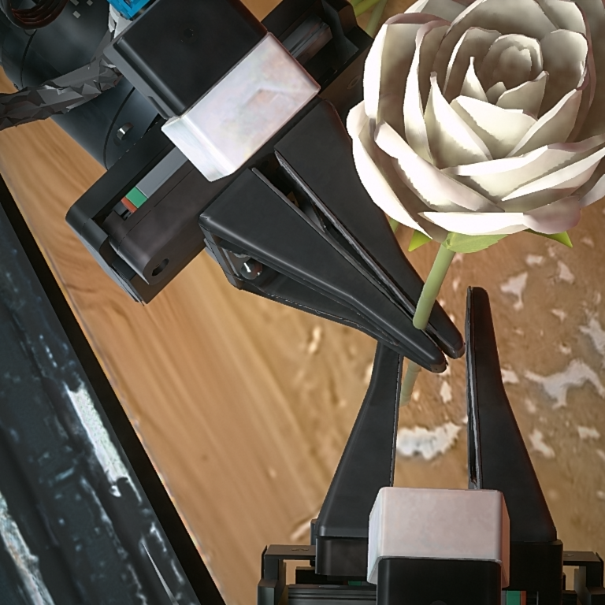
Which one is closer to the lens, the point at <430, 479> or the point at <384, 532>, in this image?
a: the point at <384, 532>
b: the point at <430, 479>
a
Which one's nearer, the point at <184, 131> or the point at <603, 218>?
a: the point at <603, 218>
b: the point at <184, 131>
b
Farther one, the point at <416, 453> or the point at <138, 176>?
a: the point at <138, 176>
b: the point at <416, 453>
b
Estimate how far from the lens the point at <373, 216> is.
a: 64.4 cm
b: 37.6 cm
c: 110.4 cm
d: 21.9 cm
a
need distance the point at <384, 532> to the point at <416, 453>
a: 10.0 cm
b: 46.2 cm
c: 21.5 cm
b
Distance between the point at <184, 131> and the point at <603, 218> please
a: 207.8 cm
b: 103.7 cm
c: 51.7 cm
c
